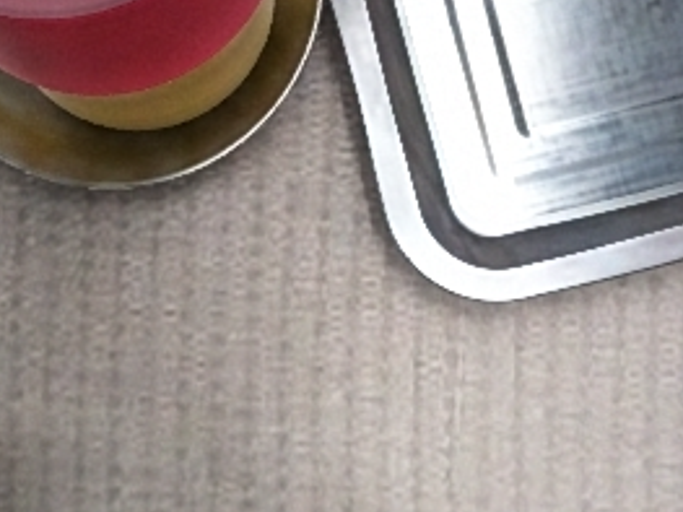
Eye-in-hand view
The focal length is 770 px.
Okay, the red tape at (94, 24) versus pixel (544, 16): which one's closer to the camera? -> the red tape at (94, 24)
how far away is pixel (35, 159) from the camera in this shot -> 0.251 meters
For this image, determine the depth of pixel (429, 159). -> 0.265 meters
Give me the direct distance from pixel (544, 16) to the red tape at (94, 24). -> 0.165 meters
